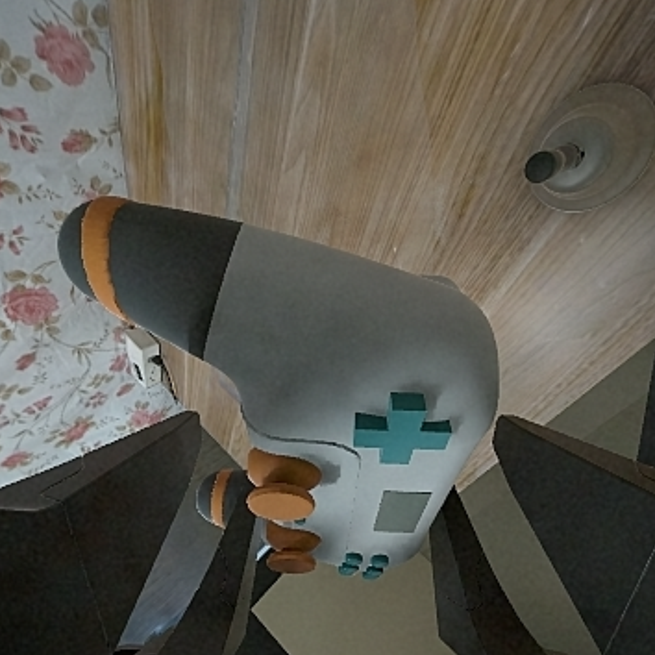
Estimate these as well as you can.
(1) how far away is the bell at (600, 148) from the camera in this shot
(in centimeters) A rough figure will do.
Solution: 24
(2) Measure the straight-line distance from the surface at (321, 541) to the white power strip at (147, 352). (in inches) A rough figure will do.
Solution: 33
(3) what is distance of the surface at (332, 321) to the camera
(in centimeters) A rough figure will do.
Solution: 8
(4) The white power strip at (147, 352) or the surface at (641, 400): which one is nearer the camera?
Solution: white power strip at (147, 352)
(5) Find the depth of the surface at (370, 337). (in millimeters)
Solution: 75
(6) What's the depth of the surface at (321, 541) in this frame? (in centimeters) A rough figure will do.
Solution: 13
